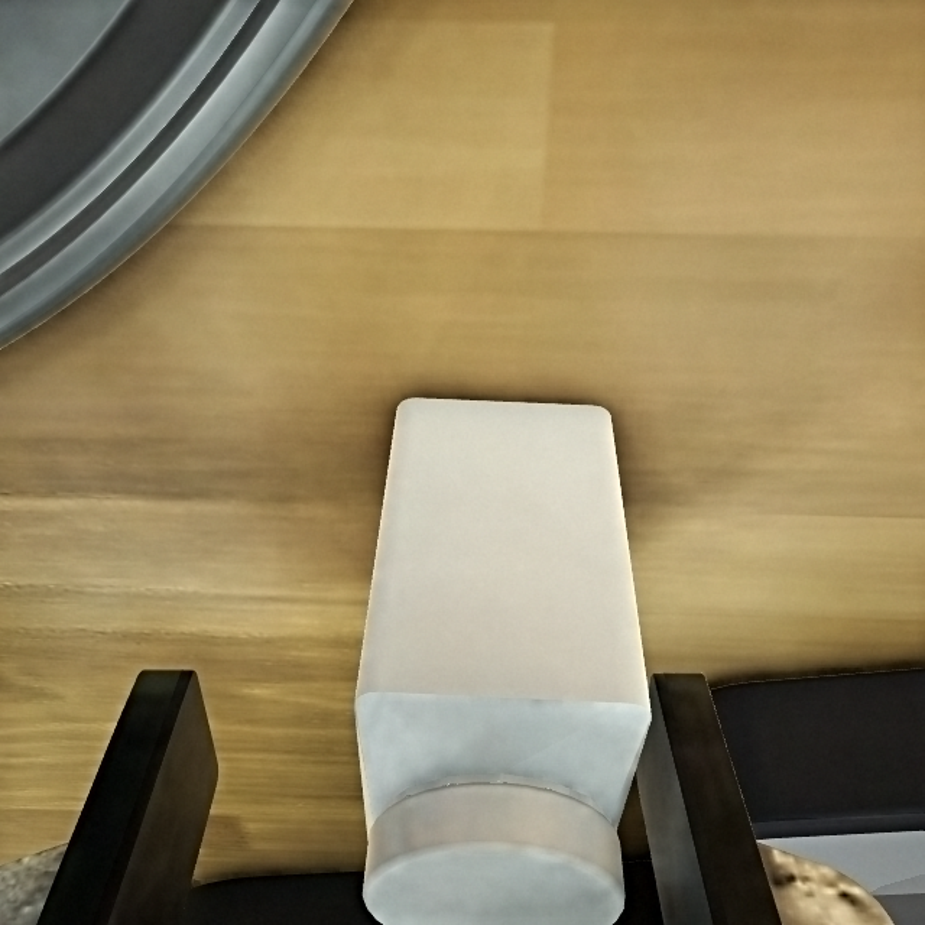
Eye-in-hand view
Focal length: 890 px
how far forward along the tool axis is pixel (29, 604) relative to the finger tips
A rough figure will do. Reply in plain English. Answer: It's 5 cm.
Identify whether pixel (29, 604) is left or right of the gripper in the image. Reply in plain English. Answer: Left!
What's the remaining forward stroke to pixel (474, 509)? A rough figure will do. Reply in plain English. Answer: 1 cm ahead.
